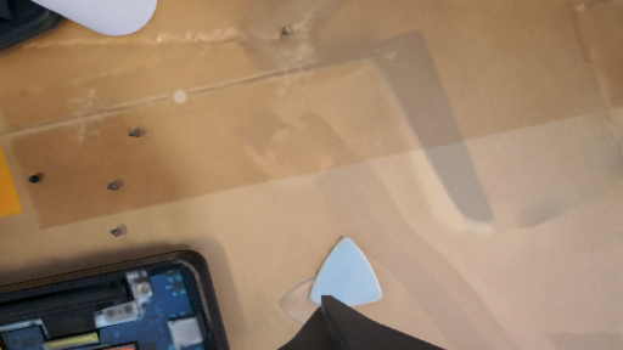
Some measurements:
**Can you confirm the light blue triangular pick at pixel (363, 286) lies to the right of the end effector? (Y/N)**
Y.

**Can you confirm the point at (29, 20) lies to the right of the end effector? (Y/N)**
N.

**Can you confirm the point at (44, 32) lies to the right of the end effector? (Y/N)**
N.

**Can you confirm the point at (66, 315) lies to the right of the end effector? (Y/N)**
N.

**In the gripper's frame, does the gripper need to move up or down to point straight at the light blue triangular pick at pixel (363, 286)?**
Down.

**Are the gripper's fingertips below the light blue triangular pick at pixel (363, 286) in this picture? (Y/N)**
Y.

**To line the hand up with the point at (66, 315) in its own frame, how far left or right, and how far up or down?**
Left 12.1 centimetres, down 3.4 centimetres.

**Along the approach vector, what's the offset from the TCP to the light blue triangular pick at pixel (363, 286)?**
Approximately 6.8 centimetres.

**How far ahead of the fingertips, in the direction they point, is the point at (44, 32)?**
Approximately 6.6 centimetres.

